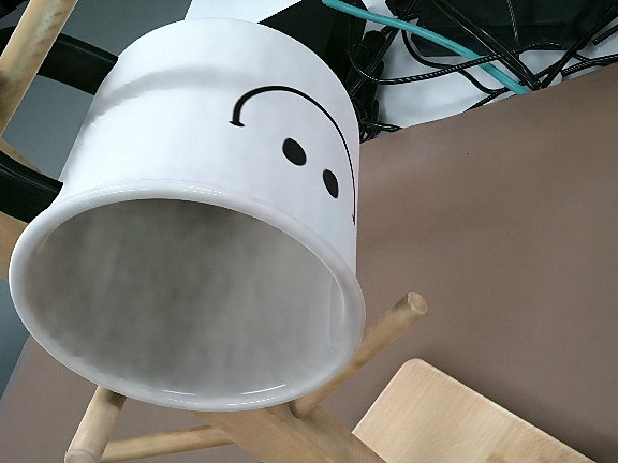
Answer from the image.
Q1. How far is the spot at pixel (459, 254) located from the white cup at (254, 214), in inches?
A1. 14.2 inches

Q2. Distance from camera to the spot at pixel (459, 254): does it exceed 50 inches?
A2. No

Q3. Which is at less depth: the spot at pixel (221, 413) or the white cup at (254, 214)?
A3. The white cup at (254, 214)

Q4. Tell me the distance from the viewpoint to the spot at pixel (416, 437). Use inches.
A4. 17.3 inches

Q5. What's the depth of the spot at pixel (211, 322) in this frame, in inches?
A5. 10.4 inches

Q6. camera to the spot at pixel (148, 90) distance pls
Use inches.
A6. 8.4 inches

Q7. Camera-to-spot at pixel (192, 3) range, in inches?
A7. 46.8 inches

